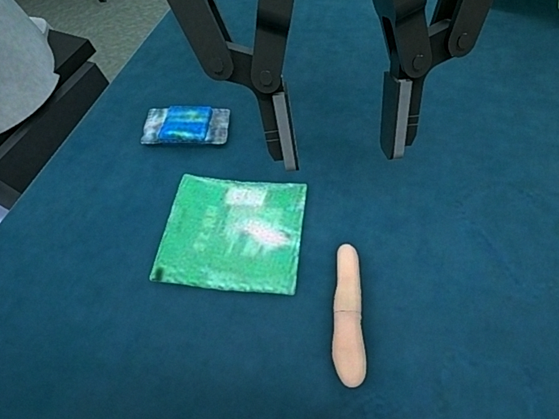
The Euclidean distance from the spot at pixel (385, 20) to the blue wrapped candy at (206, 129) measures 17.4 centimetres.
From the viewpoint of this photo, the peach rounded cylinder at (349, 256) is 19.7 centimetres away.
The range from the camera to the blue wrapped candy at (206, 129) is 28.1 centimetres.
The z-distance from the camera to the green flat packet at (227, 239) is 22.6 centimetres.
